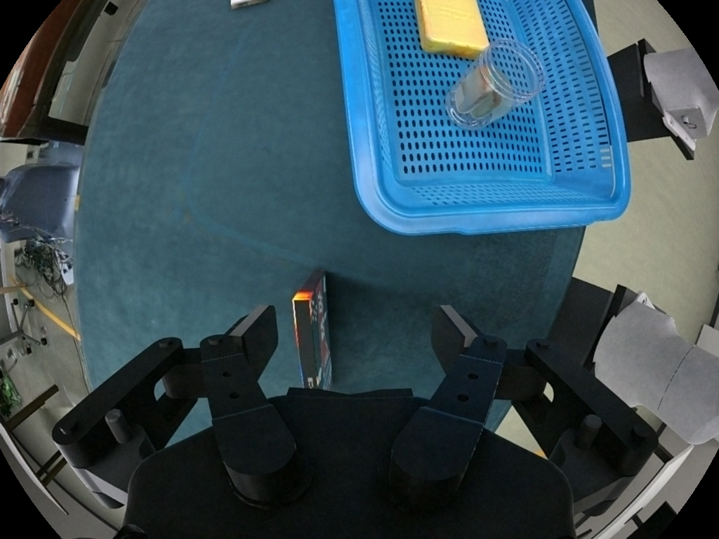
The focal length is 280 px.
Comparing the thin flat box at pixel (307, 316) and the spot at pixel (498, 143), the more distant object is the spot at pixel (498, 143).
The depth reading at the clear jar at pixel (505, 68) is 17 centimeters.
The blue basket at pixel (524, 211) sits 17 centimeters from the camera.
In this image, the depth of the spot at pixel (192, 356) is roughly 8 centimeters.
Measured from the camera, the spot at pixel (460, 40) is 20 centimeters away.
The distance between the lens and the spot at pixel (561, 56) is 18 centimeters.
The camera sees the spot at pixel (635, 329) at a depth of 24 centimeters.
